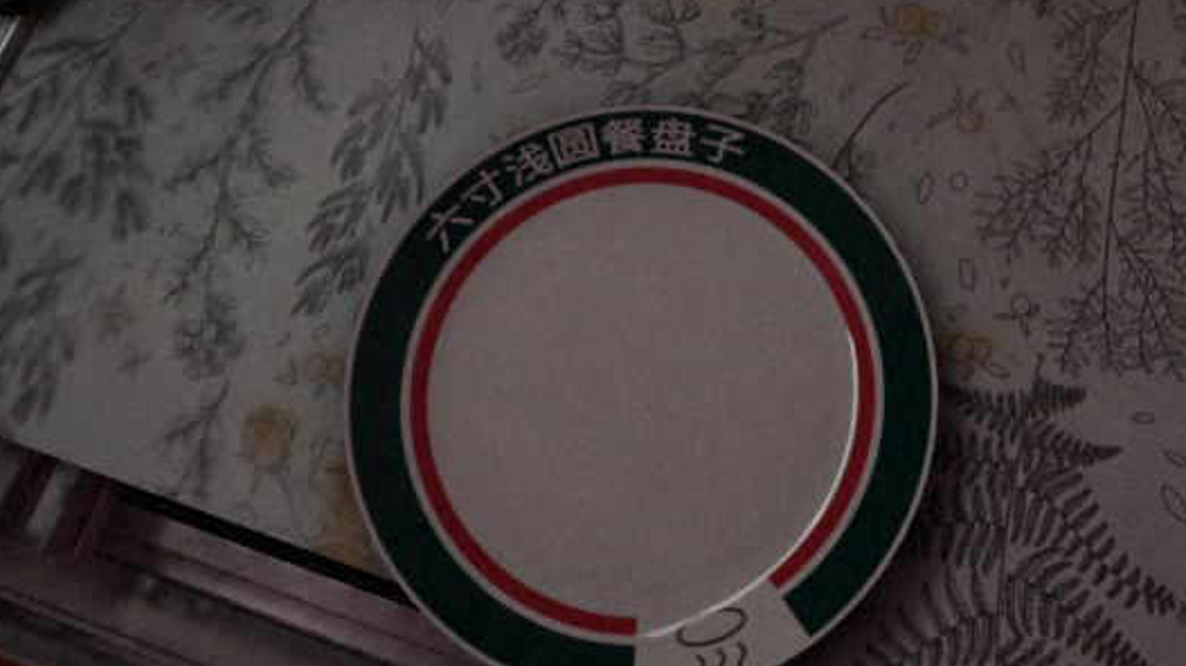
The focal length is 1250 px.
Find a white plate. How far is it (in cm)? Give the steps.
Location: (660, 419)
Endpoints: (344, 405), (937, 405)
Size in pixels = 937 - 344 = 593 px
True size ≈ 18.1 cm
Distance = focal length · true size / size in pixels = 1250 · 18.1 / 593 = 38.2 cm
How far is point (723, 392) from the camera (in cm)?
39.0
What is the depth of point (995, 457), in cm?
38.1
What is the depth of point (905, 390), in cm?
37.7
